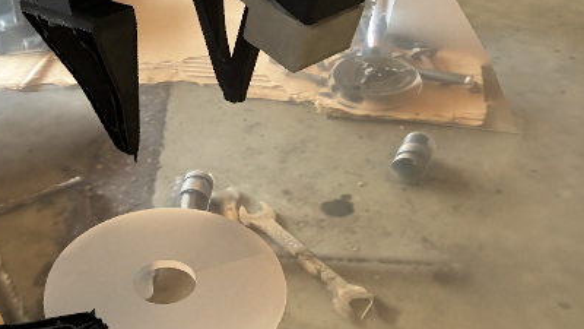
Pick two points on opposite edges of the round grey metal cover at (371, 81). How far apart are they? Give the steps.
Physical size: about 8.5 cm
Edge pixels: (328, 81), (421, 81)
Size in the image = 421 - 328 = 93 px
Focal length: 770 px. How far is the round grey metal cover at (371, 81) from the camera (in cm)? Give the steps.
Depth = focal length * physical size / size in the image = 770 * 8.5 / 93 = 70.4 cm
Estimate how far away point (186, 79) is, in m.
0.768
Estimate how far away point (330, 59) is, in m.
0.787
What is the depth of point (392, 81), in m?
0.716
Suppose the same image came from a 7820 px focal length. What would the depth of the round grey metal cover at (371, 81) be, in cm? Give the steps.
Depth = focal length * physical size / size in the image = 7820 * 8.5 / 93 = 714.7 cm
